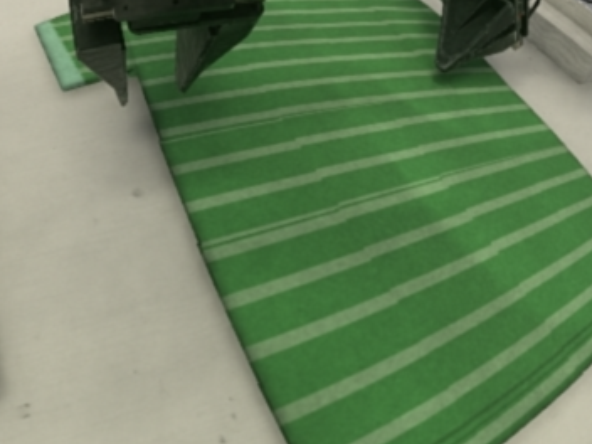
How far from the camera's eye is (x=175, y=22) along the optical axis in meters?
0.172

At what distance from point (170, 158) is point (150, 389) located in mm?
125

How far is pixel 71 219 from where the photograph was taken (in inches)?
8.27

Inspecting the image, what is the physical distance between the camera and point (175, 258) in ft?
0.686

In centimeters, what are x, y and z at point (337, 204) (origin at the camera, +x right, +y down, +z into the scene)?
(2.2, -0.9, 24.2)

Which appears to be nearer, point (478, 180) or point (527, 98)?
point (478, 180)

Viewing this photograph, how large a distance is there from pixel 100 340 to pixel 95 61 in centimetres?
12.1

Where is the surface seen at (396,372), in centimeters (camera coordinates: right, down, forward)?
(4.4, 6.6, 18.9)

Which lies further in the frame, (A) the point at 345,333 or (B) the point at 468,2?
(B) the point at 468,2

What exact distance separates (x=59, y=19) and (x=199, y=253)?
25.7cm

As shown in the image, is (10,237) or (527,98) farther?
(527,98)

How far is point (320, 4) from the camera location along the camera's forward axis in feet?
1.288

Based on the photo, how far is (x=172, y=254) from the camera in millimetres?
210

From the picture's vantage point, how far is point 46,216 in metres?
0.208

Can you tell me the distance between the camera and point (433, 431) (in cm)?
17.4

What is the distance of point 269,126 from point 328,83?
70mm

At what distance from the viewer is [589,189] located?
303 millimetres
